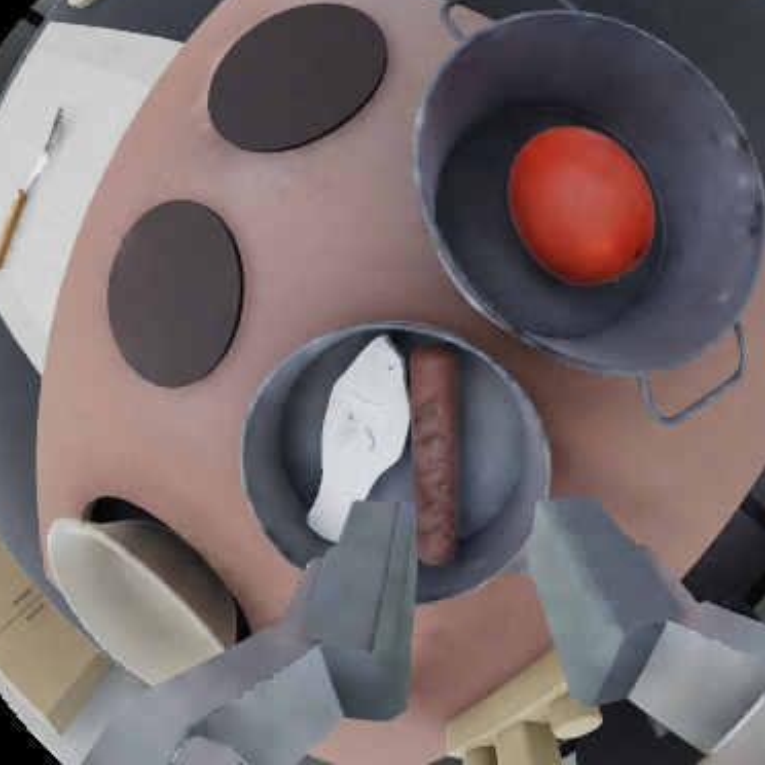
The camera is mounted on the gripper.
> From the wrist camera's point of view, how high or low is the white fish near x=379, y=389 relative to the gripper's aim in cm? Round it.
Up 1 centimeter
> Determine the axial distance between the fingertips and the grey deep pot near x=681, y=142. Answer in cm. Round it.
6 centimeters
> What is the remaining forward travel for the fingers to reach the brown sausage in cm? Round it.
8 centimeters
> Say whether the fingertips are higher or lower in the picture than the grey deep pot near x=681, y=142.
Lower
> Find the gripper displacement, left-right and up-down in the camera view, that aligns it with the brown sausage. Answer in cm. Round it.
Left 1 centimeter, up 0 centimeters
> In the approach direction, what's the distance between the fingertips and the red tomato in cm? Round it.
5 centimeters
